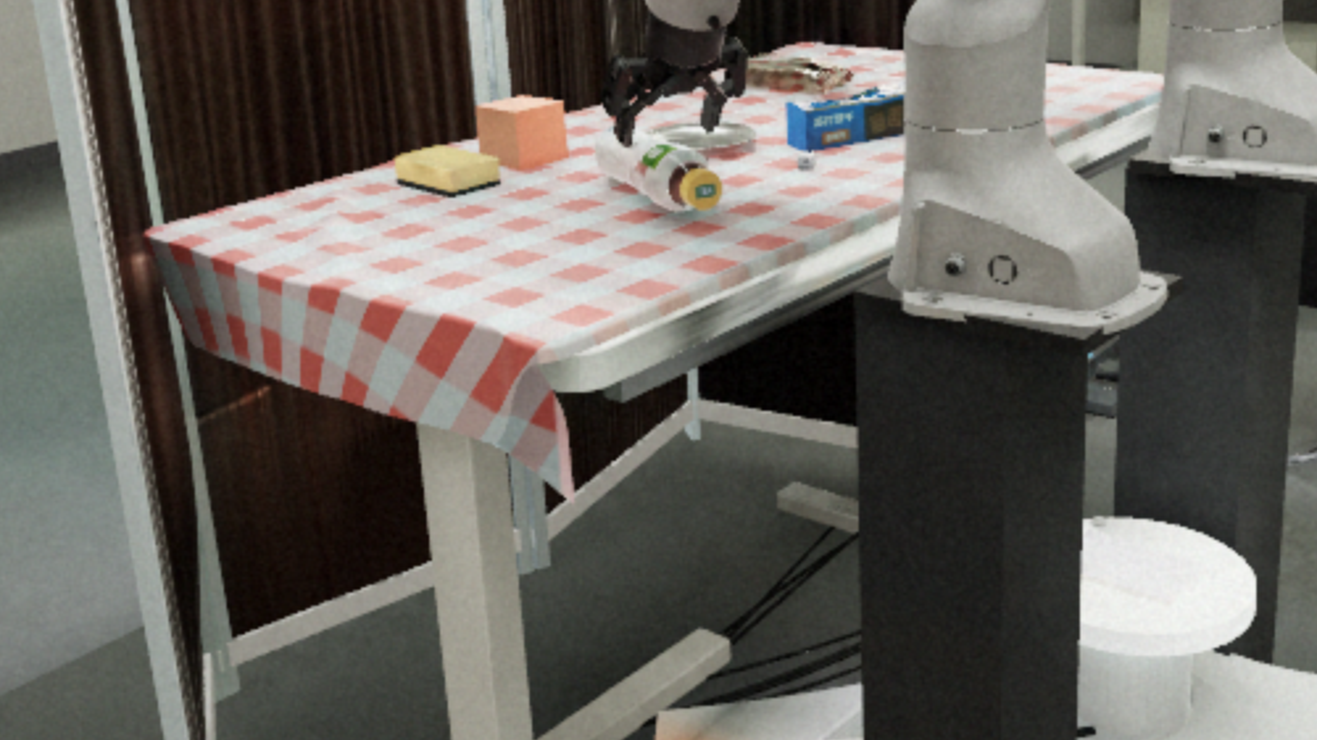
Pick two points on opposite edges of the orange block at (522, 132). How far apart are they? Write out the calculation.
True size: about 10.0 cm
Edges: (479, 138), (565, 127)
Apparent size = sqrt((565 - 479)^2 + (138 - 127)^2) = 87 px
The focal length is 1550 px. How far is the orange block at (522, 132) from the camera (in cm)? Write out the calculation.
Depth = focal length * true size / apparent size = 1550 * 10.0 / 87 = 178.2 cm
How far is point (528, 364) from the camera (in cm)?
122.7
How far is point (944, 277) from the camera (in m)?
1.225
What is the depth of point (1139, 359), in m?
1.686
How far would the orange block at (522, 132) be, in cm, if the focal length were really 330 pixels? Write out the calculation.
Depth = focal length * true size / apparent size = 330 * 10.0 / 87 = 37.9 cm
